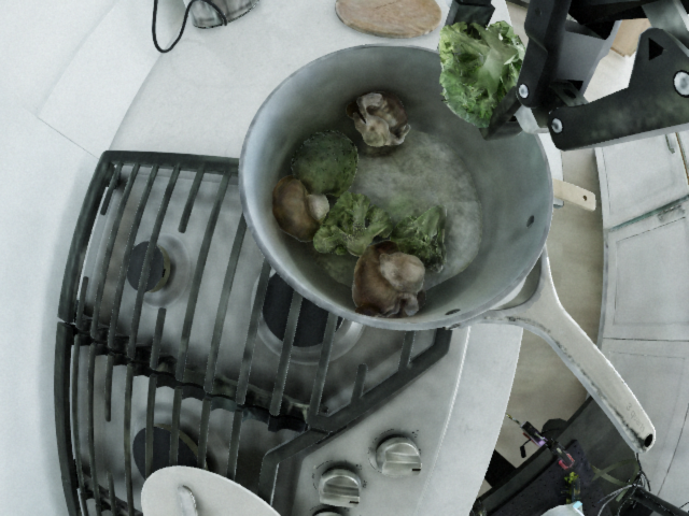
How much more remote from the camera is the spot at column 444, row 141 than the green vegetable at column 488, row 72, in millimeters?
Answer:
About 165 mm
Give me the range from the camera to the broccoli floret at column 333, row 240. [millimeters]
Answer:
About 224 mm
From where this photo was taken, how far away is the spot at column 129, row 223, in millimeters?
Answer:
About 360 mm
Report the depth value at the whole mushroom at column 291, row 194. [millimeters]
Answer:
About 224 mm
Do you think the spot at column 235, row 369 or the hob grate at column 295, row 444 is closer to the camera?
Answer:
The hob grate at column 295, row 444
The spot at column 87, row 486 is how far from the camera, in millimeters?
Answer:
About 240 mm
